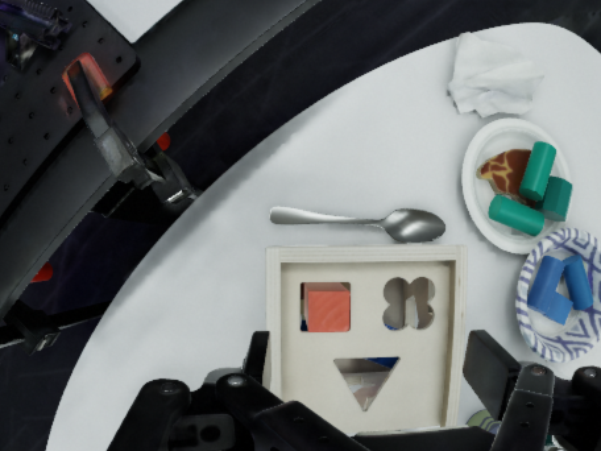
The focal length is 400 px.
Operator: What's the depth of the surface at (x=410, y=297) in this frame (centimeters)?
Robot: About 36.8 cm
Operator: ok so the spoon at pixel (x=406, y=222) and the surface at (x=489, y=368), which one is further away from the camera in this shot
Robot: The spoon at pixel (x=406, y=222)
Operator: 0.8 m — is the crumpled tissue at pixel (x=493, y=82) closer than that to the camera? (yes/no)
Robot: Yes
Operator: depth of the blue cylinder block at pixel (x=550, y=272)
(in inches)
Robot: About 15.0 in
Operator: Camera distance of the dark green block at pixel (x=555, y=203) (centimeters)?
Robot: About 37.3 cm
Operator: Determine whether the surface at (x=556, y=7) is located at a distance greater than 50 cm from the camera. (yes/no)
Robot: Yes
